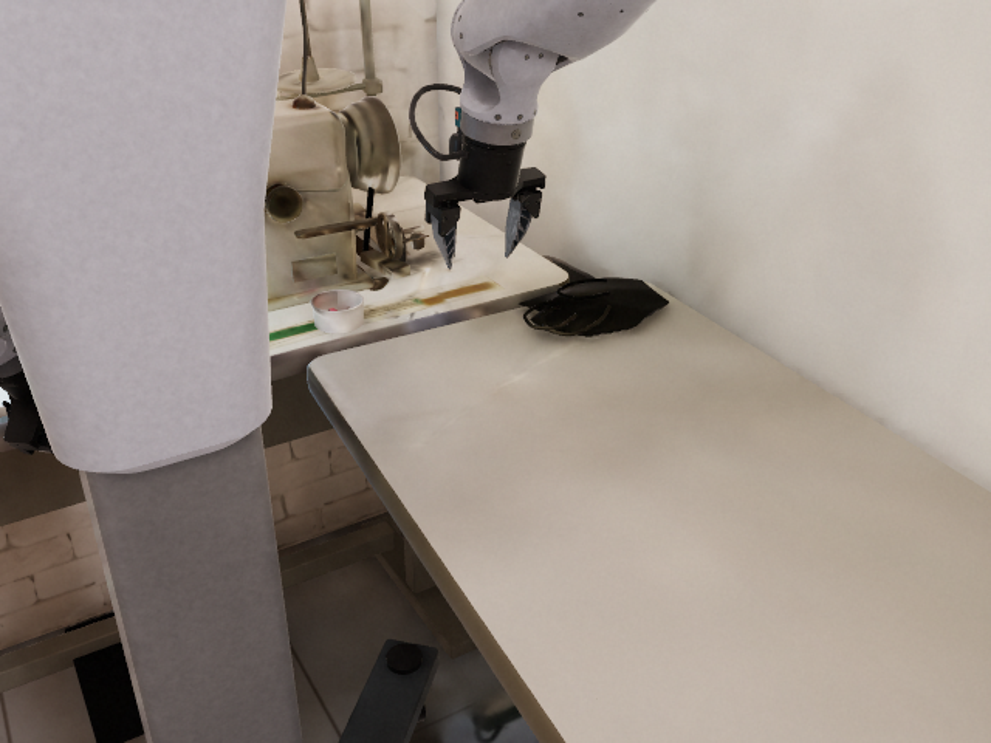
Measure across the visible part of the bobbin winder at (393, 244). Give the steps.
Real size ≈ 6.8 cm
Edges: (379, 272), (402, 227)
Size in pixels = sqrt((402 - 379)^2 + (272 - 227)^2) = 51 px
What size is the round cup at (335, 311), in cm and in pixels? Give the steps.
Real size ≈ 5.9 cm
Edges: (312, 311), (363, 311)
Size in pixels = 363 - 312 = 51 px
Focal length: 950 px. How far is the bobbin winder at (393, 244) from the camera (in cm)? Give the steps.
Distance = focal length * real size / size in pixels = 950 * 6.8 / 51 = 126.7 cm
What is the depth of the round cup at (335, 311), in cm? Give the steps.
Distance = focal length * real size / size in pixels = 950 * 5.9 / 51 = 109.9 cm
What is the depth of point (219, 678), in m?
0.754
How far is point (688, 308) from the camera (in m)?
1.204
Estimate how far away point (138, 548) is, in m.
0.664
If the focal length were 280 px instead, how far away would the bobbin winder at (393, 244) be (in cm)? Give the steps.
Distance = focal length * real size / size in pixels = 280 * 6.8 / 51 = 37.3 cm
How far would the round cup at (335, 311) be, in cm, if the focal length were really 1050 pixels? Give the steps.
Distance = focal length * real size / size in pixels = 1050 * 5.9 / 51 = 121.5 cm
